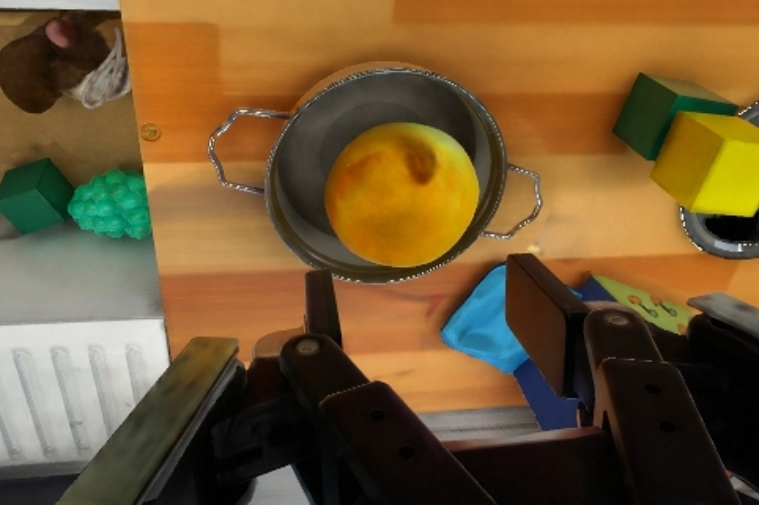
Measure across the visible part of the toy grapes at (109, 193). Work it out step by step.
True span ≈ 3.9 cm
Endpoints: (108, 235), (111, 170)
Span in pixels = sqrt((111 - 108)^2 + (235 - 170)^2) = 65 px
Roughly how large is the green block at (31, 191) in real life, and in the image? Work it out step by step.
True span ≈ 4.6 cm
Endpoints: (9, 169), (62, 223)
Span in pixels = sqrt((62 - 9)^2 + (223 - 169)^2) = 76 px
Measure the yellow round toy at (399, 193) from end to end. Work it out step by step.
True span ≈ 5.7 cm
Endpoints: (335, 161), (467, 227)
Span in pixels = sqrt((467 - 335)^2 + (227 - 161)^2) = 148 px
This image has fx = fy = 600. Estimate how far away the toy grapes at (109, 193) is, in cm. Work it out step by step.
Distance = focal length * true span / span in pixels = 600 * 3.9 / 65 = 36.0 cm
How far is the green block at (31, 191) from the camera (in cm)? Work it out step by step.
Distance = focal length * true span / span in pixels = 600 * 4.6 / 76 = 36.3 cm
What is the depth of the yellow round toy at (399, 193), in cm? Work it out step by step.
Distance = focal length * true span / span in pixels = 600 * 5.7 / 148 = 23.1 cm
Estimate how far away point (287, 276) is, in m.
0.297
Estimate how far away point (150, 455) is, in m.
0.085
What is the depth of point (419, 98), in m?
0.256
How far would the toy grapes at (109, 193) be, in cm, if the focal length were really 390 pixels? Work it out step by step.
Distance = focal length * true span / span in pixels = 390 * 3.9 / 65 = 23.4 cm
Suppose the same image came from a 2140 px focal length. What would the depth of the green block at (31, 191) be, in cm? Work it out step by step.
Distance = focal length * true span / span in pixels = 2140 * 4.6 / 76 = 129.5 cm
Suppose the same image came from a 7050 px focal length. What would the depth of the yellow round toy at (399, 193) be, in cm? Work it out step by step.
Distance = focal length * true span / span in pixels = 7050 * 5.7 / 148 = 271.5 cm
